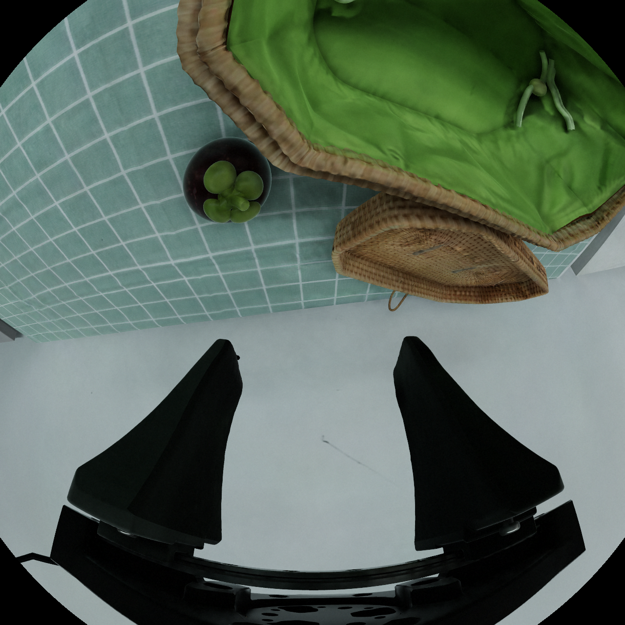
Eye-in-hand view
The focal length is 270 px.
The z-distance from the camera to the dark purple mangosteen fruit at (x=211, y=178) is 0.13m.
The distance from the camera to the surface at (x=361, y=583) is 0.04m.
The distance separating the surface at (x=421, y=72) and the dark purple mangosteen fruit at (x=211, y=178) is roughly 0.14m.
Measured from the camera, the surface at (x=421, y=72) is 0.10m away.
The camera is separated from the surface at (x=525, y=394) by 0.30m.
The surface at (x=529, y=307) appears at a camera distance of 0.37m.
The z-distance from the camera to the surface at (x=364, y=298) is 0.38m.
